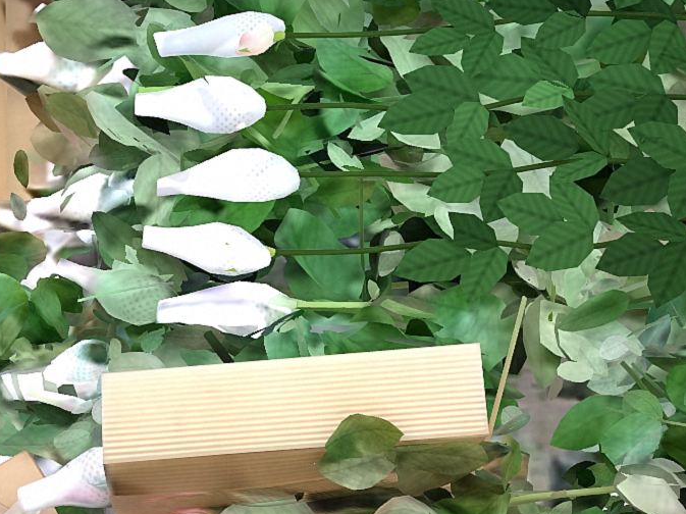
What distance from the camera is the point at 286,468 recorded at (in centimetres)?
109.8

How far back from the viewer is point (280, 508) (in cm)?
114.5

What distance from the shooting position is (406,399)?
1.093m

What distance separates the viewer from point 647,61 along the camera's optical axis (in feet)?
4.335

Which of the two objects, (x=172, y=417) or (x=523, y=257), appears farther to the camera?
(x=523, y=257)

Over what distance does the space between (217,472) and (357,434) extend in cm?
8.2

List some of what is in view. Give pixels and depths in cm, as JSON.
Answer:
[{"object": "green leafy plant", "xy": [534, 133], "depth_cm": 125.4}]

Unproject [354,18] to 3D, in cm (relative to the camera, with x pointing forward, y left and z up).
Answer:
(135.3, -0.8, 16.1)

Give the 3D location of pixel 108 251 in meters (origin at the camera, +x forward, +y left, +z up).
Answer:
(1.283, 0.151, 0.004)

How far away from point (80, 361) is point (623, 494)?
0.351 meters

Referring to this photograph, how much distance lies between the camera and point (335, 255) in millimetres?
1241

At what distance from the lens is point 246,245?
3.955 feet

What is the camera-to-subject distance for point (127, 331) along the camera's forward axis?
1.275m

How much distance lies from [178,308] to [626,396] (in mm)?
278

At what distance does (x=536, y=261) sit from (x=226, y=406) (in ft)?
0.776

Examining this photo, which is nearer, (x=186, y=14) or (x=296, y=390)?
(x=296, y=390)

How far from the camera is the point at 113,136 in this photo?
129.9cm

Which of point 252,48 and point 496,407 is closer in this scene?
point 496,407
